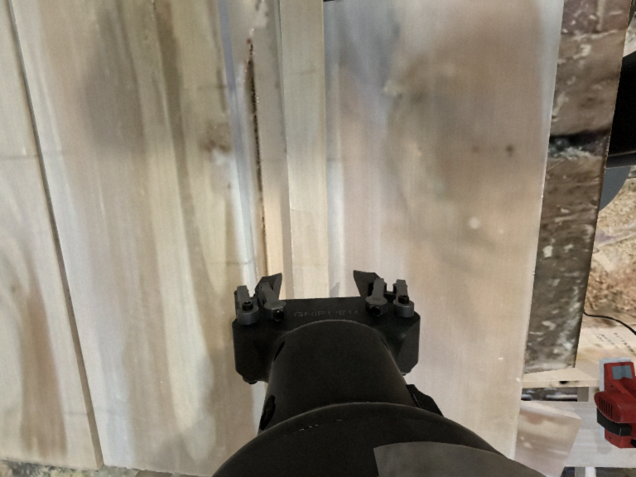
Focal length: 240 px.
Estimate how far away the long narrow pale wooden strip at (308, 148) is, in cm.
21.6
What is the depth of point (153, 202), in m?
0.247
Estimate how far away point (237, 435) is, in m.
0.284
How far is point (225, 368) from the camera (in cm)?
27.0
